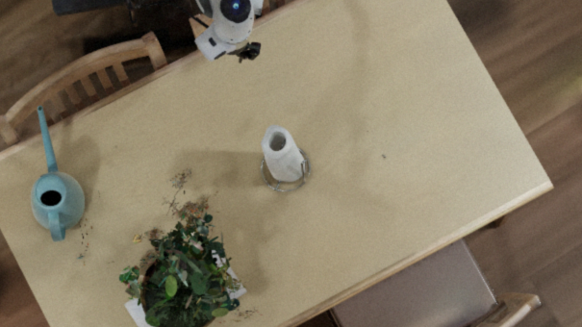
Q1. Depth to the dining chair at pixel (143, 44), please. Answer in metres.
A1. 4.69

Q2. Depth of the plant at pixel (191, 282) from the viewer? Answer in metres.
A2. 4.47

Q3. I need to know if the blue watering can at pixel (57, 199) is closer than 3 metres to the camera.
A3. No.

Q4. please estimate depth for the white paper towel roll at pixel (288, 157)
Answer in metres.
A4. 4.48

Q5. So how far away from us is the spot at pixel (359, 51) in this picture? Answer in metres.
A5. 4.78

Q6. I need to know which is nearer the camera, the spot at pixel (462, 136) or the spot at pixel (248, 0).
A6. spot at pixel (248, 0)

Q7. Give me the depth of the spot at pixel (265, 199). Answer in metres.
A7. 4.71

Q8. Is the separation between the spot at pixel (318, 170) and the camera under 9.1 metres?
A8. Yes.

